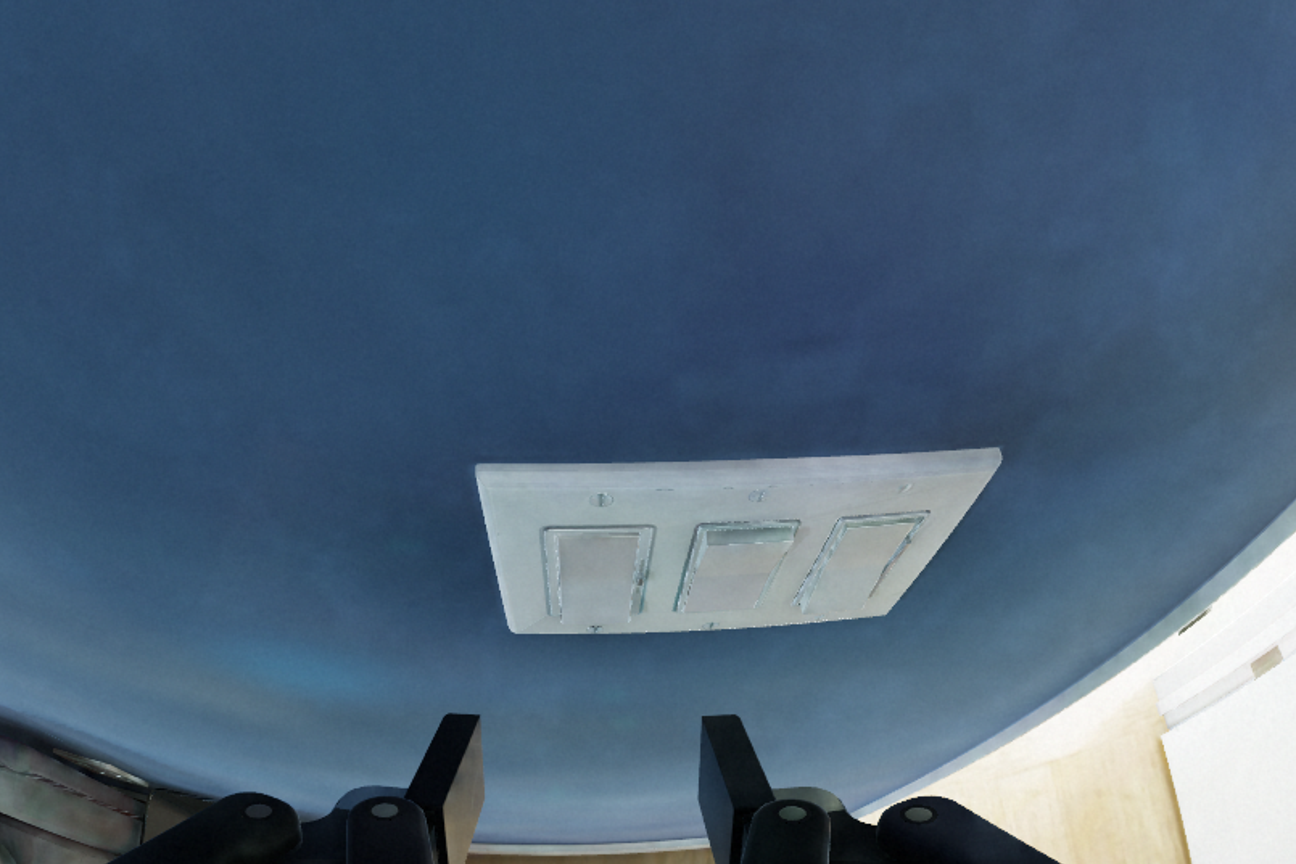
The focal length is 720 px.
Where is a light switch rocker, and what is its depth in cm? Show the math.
Location: (606, 576)
Edges: (558, 578), (634, 578)
Size in the image = 634 − 558 = 76 px
Physical size ≈ 2.5 cm
Distance = focal length × physical size / size in the image = 720 × 2.5 / 76 = 23.7 cm
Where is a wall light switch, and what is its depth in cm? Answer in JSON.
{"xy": [556, 497], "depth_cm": 19.9}
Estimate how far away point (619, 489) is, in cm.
19.7
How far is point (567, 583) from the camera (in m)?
0.233
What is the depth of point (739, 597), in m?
0.248
